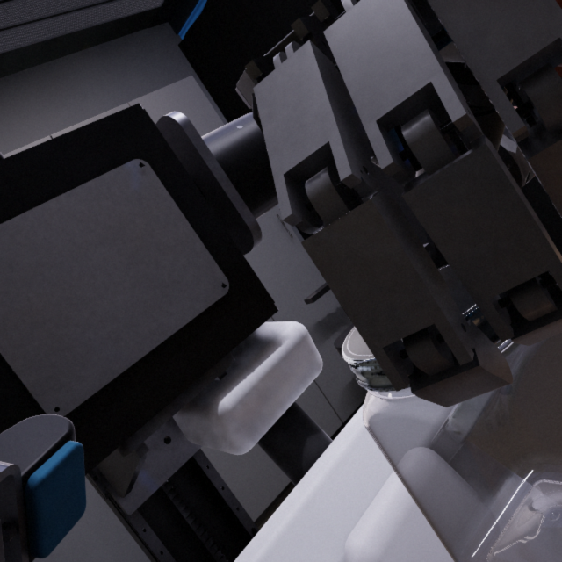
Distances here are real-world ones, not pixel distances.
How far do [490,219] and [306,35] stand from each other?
0.304 ft

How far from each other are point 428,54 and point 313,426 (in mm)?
566

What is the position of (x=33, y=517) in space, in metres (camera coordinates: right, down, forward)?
(-0.054, 0.052, 0.120)

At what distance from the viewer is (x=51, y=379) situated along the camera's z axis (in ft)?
1.591

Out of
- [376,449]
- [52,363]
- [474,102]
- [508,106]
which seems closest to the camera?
[508,106]

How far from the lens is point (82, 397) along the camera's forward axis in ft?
1.625

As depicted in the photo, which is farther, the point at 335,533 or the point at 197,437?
the point at 197,437

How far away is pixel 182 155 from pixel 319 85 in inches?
19.70

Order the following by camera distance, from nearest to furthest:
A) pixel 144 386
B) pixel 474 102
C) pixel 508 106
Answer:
pixel 508 106 → pixel 474 102 → pixel 144 386

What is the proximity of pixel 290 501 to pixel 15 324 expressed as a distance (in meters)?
0.327

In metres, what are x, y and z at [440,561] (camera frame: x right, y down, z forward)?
(0.162, 0.286, 0.561)

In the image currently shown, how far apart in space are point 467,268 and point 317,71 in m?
0.079

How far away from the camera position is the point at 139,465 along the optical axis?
580 millimetres

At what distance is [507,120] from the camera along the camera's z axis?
154 mm

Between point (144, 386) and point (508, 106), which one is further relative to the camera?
point (144, 386)

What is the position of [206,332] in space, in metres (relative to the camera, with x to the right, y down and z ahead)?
(-0.079, 0.054, 0.583)

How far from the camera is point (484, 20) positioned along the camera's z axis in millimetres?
158

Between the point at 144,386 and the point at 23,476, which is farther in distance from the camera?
the point at 144,386

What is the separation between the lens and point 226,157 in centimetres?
68.4

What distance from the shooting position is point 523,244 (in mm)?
156

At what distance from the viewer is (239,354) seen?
652 millimetres

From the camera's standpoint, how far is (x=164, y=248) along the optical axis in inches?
22.66

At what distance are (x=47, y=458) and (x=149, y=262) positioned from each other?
1.472ft
